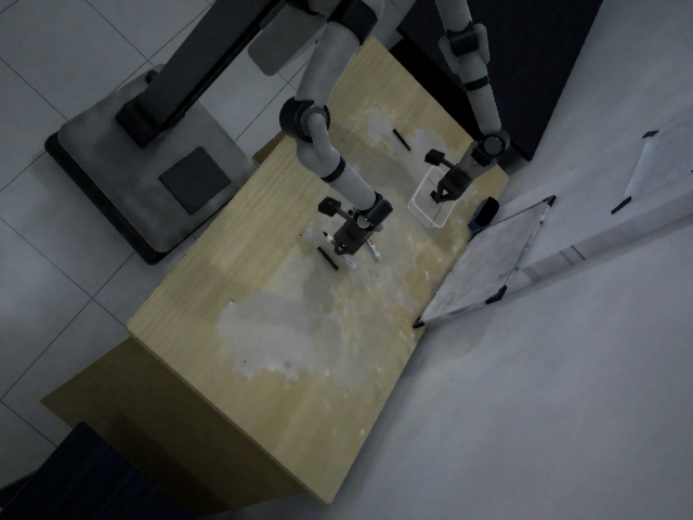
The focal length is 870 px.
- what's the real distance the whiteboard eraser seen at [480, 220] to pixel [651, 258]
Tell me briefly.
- Roughly 0.76m.
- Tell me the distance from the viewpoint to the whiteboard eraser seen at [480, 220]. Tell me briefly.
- Looks like 2.47m.
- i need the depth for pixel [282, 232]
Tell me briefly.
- Estimated at 2.11m.
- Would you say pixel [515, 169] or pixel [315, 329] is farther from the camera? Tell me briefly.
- Pixel [515, 169] is the more distant one.
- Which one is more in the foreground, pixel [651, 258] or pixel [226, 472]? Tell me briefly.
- That's pixel [651, 258].
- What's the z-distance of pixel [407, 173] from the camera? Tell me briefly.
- Estimated at 2.42m.
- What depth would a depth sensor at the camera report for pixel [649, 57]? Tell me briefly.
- Roughly 2.65m.
